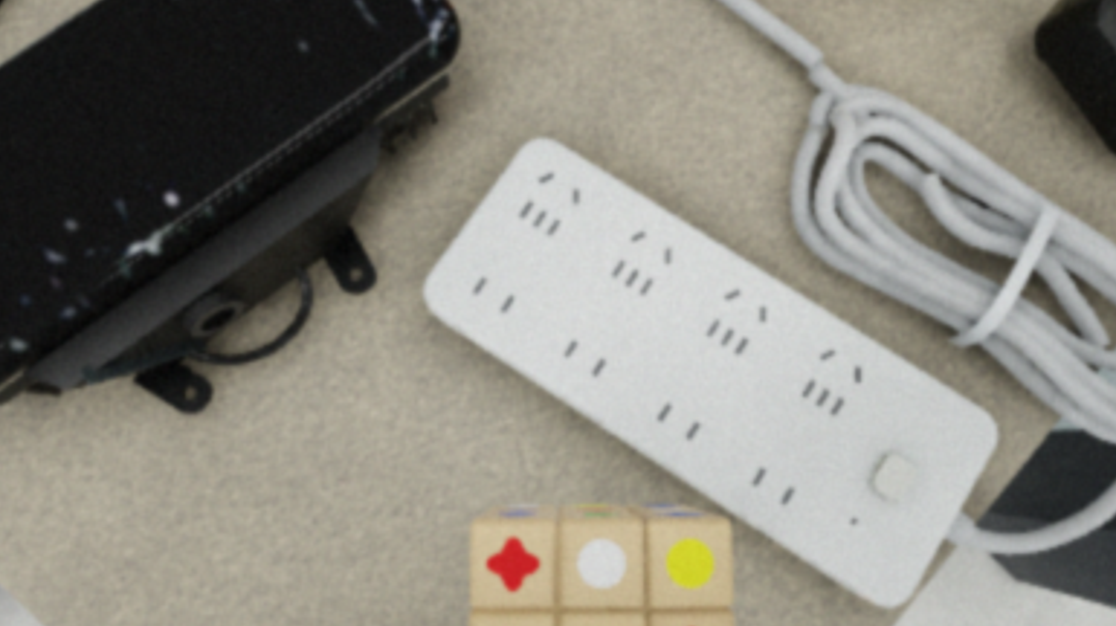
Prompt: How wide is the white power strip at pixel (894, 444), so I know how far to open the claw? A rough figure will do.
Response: 0.08 meters.

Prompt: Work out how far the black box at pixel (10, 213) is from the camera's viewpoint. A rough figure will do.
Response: 0.25 meters.

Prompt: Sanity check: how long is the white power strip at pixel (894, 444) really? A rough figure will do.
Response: 0.23 meters.

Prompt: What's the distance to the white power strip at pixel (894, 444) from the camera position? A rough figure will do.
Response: 0.28 meters.

